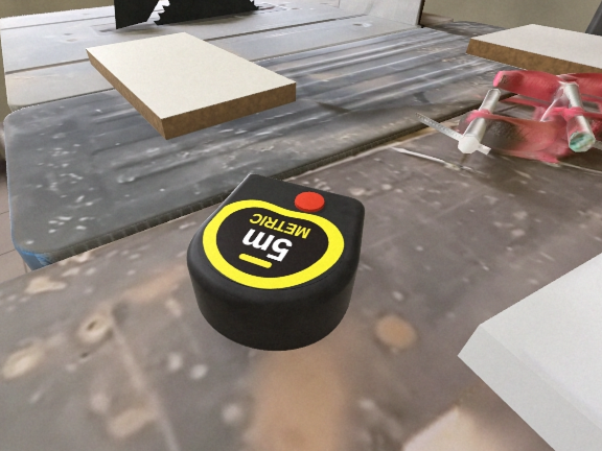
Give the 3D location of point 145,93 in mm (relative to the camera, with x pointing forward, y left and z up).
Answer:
(269, 130, 109)

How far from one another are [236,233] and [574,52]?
1.380 ft

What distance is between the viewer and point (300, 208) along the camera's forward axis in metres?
0.138

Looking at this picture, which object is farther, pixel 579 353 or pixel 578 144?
pixel 578 144

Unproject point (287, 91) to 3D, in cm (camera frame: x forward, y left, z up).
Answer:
(29.4, 1.4, 11.6)

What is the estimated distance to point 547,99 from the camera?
30.6 cm

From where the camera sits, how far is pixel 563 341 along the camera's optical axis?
87 millimetres

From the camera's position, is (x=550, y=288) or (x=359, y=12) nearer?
(x=550, y=288)

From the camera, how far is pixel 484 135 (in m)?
0.245

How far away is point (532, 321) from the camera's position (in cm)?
9.1

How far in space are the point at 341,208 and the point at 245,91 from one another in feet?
0.595

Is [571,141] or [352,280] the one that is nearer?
[352,280]

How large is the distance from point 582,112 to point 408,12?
15.05 inches

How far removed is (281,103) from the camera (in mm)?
297

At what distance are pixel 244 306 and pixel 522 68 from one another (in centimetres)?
41.7

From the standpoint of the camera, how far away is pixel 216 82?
290 millimetres

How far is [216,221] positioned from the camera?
13.1 cm
